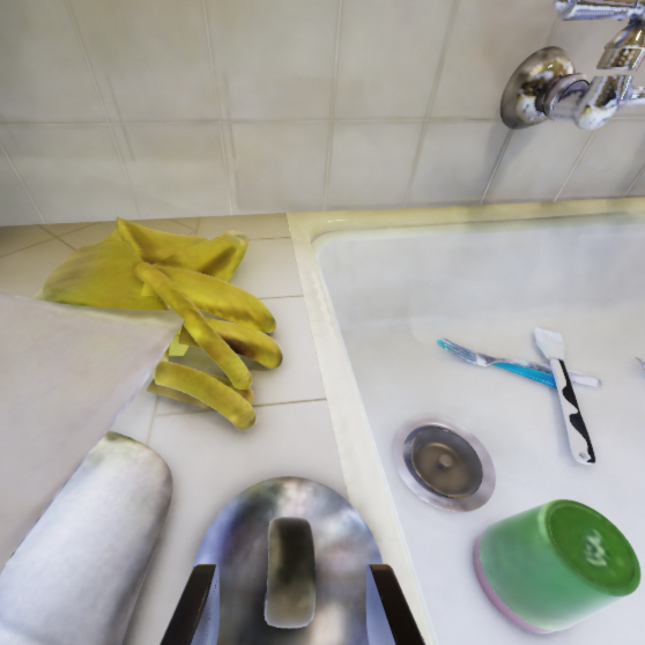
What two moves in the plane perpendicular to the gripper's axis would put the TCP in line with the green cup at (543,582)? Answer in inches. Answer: right by 6.9 in, down by 3.8 in
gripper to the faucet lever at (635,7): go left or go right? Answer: right
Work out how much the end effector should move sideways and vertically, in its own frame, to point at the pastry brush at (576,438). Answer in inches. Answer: right by 12.6 in, down by 1.6 in
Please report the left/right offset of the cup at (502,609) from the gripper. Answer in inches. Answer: right by 6.8 in
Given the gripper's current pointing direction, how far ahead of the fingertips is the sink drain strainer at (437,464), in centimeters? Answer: 28.4 cm
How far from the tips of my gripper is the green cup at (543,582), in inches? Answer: 9.4 in
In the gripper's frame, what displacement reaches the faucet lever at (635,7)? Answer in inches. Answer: right by 10.2 in, up by 12.8 in, forward by 5.7 in
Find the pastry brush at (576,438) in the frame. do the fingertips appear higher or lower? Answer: lower
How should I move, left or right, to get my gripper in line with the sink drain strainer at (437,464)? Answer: right
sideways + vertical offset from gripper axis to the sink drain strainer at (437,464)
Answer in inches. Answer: right by 6.8 in, down by 3.1 in
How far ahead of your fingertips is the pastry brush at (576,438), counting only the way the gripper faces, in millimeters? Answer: 263 mm
